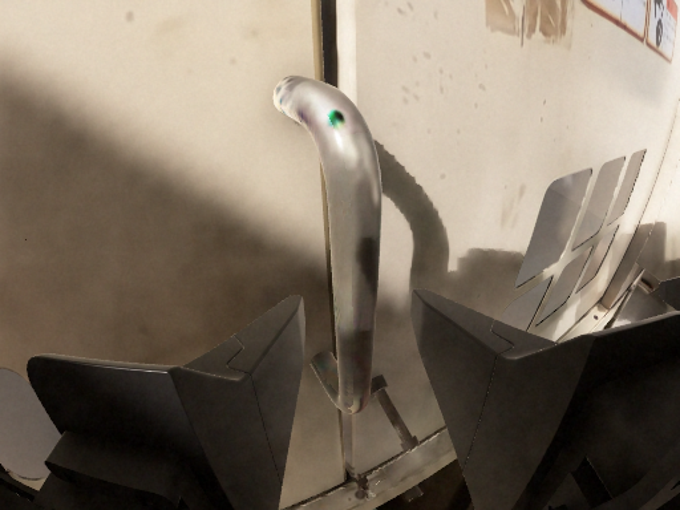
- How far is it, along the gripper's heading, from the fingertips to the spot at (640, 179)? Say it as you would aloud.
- Twenty-one centimetres
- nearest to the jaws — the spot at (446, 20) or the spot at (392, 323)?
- The spot at (392, 323)
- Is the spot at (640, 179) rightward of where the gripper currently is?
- Yep
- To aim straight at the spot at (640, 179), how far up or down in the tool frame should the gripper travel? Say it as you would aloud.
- Four centimetres up
